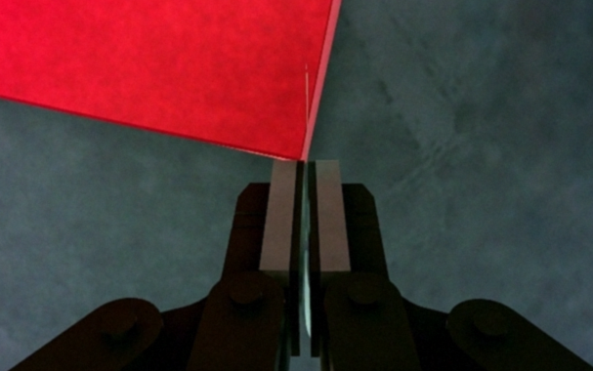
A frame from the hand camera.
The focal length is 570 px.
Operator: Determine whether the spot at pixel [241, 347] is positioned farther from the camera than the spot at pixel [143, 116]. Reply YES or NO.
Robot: NO
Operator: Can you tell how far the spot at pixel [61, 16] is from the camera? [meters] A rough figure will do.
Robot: 0.15 m
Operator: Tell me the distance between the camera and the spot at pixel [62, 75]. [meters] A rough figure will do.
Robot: 0.16 m
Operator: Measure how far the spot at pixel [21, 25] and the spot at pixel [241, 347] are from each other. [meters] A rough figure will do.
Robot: 0.11 m
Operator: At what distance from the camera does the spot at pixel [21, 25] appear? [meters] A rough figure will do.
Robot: 0.15 m
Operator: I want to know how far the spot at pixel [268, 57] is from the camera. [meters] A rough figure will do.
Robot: 0.15 m
